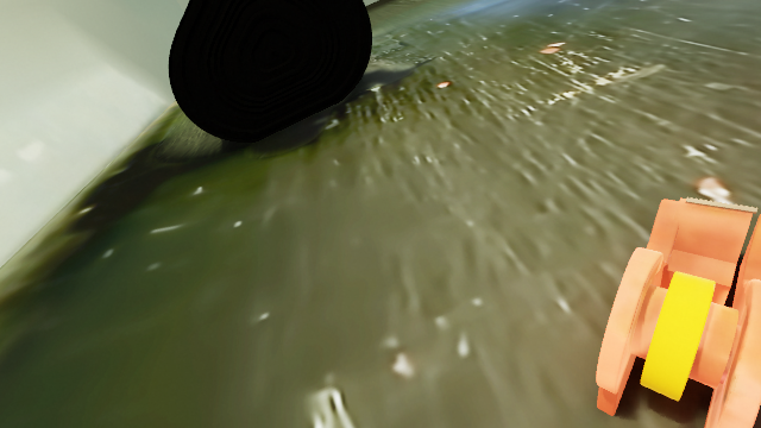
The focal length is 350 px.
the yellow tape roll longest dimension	4 centimeters
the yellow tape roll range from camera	10 centimeters
